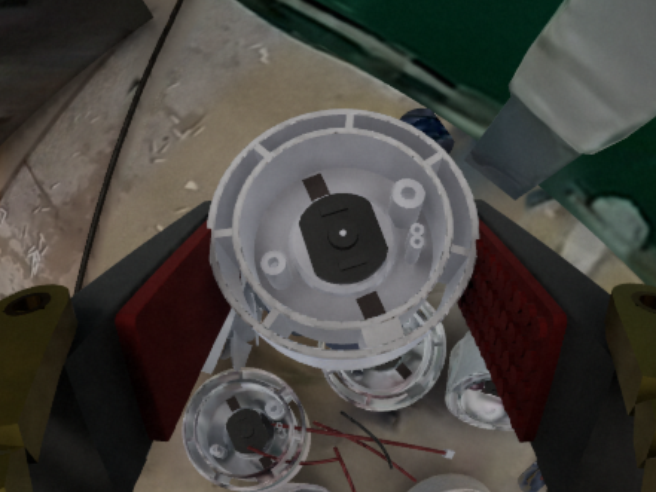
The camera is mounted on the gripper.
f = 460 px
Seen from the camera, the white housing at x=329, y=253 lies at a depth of 9 cm.
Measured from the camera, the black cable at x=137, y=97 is 23 cm away.
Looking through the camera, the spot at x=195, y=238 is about 8 cm away.
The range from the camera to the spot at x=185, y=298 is 7 cm.
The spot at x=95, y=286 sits 6 cm from the camera.
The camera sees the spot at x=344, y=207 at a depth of 10 cm.
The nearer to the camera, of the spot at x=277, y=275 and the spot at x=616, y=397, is the spot at x=616, y=397.
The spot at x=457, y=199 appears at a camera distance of 9 cm.
